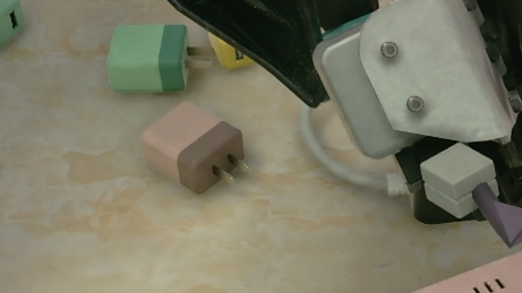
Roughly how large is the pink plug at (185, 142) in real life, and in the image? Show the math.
Actual size ≈ 5.3 cm
Endpoints: (153, 123), (232, 170)
Apparent size = sqrt((232 - 153)^2 + (170 - 123)^2) = 92 px
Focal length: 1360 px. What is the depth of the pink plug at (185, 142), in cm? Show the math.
Distance = focal length * actual size / apparent size = 1360 * 5.3 / 92 = 78.3 cm
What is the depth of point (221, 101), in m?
0.837
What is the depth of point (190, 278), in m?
0.733
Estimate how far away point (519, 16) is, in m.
0.489
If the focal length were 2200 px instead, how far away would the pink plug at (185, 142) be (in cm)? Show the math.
Distance = focal length * actual size / apparent size = 2200 * 5.3 / 92 = 126.7 cm
